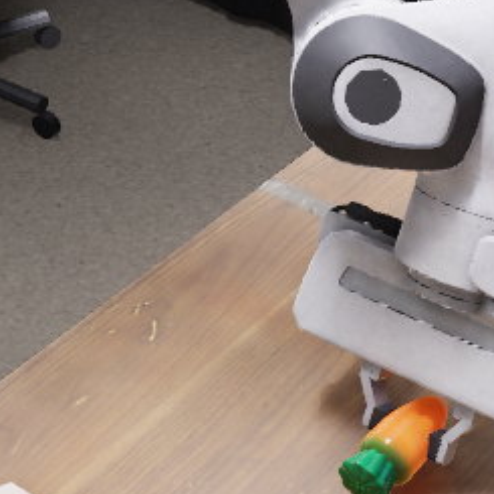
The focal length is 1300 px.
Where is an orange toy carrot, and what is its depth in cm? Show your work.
Pixel: (372, 486)
Edge pixels: (375, 427), (419, 469)
Size in the image = sqrt((419 - 375)^2 + (469 - 427)^2) = 61 px
Physical size ≈ 3.9 cm
Distance from the camera = focal length * physical size / size in the image = 1300 * 3.9 / 61 = 83.1 cm
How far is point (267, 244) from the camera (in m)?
1.05
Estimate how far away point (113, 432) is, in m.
0.89
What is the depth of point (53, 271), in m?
2.36
